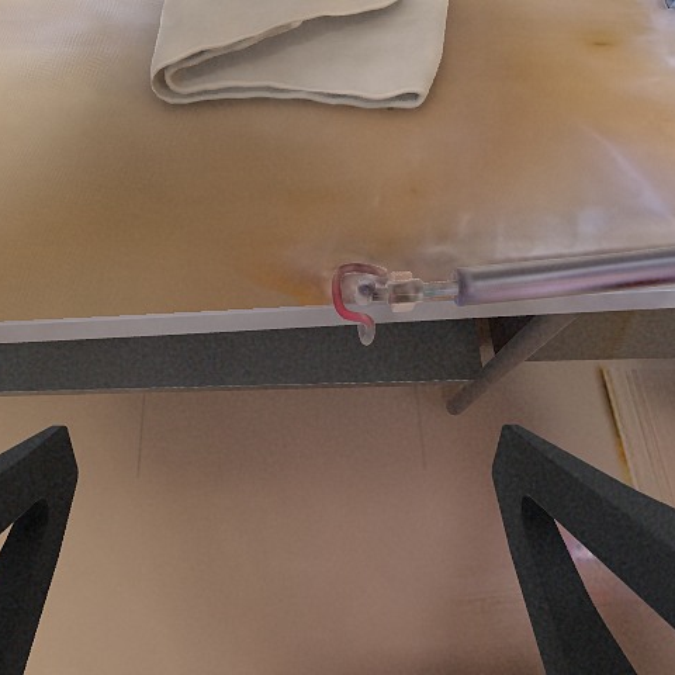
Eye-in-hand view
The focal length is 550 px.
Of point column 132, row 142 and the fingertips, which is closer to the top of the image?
Point column 132, row 142

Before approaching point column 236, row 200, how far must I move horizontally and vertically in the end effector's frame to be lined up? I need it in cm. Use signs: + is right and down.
[-4.3, 5.9]

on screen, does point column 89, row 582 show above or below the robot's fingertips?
Below

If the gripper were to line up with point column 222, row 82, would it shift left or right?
left

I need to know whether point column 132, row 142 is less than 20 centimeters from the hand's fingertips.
No

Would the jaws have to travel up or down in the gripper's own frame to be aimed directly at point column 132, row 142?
down

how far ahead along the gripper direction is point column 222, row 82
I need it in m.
0.439

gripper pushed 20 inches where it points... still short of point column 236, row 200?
No

